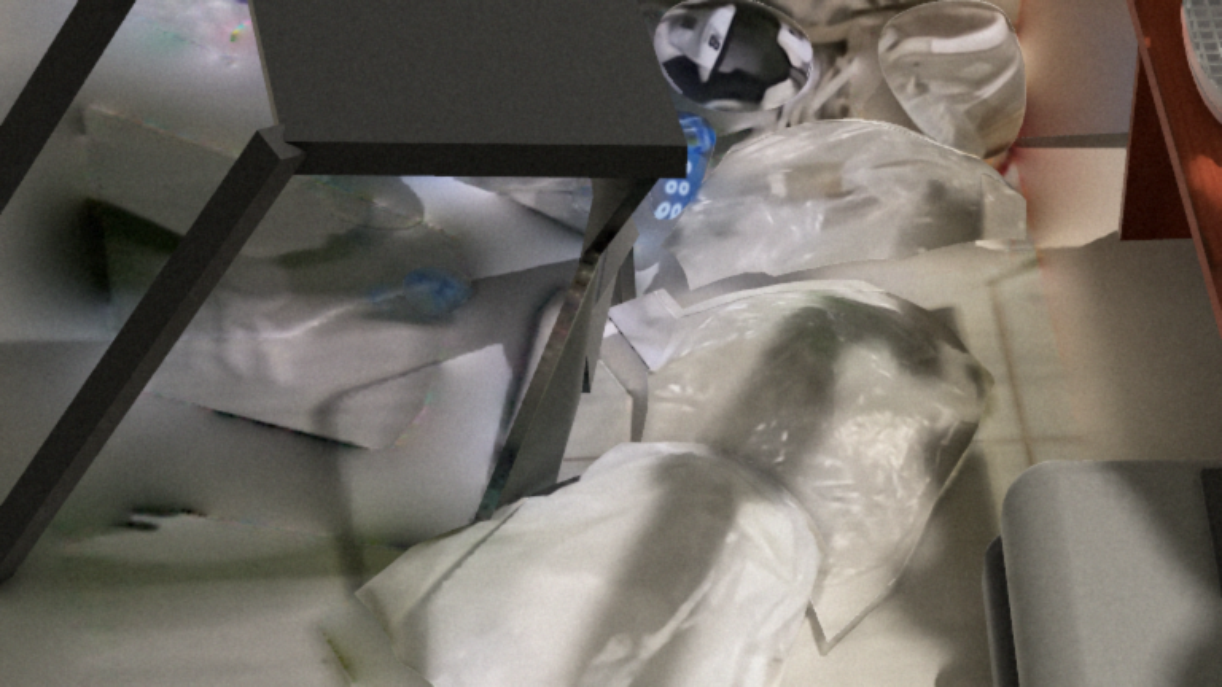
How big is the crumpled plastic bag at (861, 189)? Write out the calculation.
Physical span ≈ 26.8 cm
Endpoints: (682, 214), (995, 171)
Span in the image = √((995 - 682)² + (214 - 171)²) = 316 px
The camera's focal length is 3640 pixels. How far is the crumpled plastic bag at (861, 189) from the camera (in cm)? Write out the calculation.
Distance from the camera = focal length × physical span / span in the image = 3640 × 26.8 / 316 = 308.7 cm
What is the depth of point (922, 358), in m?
2.909
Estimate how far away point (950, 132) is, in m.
3.052
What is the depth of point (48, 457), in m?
2.706
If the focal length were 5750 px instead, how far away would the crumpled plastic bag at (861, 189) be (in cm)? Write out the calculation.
Distance from the camera = focal length × physical span / span in the image = 5750 × 26.8 / 316 = 487.7 cm
